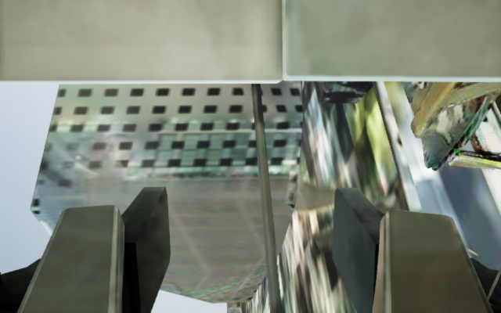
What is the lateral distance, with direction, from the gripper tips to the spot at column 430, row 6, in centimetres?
The arm's lateral step to align the jaws with the spot at column 430, row 6 is 5.6 centimeters right.
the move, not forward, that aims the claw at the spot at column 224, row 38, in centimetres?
To face the spot at column 224, row 38 head-on, the hand should translate 1.0 centimeters left and 5.1 centimeters up.
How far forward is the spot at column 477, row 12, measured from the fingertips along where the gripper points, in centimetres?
Only counting the approach direction, the spot at column 477, row 12 is forward of the fingertip plane by 3.0 centimeters.
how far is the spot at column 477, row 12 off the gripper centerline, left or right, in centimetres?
Lining my fingers up with the spot at column 477, row 12 takes a sideways move of 7.2 centimeters right.
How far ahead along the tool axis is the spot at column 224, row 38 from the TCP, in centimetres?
Along the gripper's pointing direction, the spot at column 224, row 38 lies ahead of the fingertips by 3.3 centimeters.
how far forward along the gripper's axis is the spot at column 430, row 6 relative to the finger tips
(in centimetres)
The gripper's remaining advance to be level with the spot at column 430, row 6 is 2.9 centimeters.
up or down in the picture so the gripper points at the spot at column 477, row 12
Going by the hand-eye camera, the hand must shift toward the spot at column 477, row 12 up.
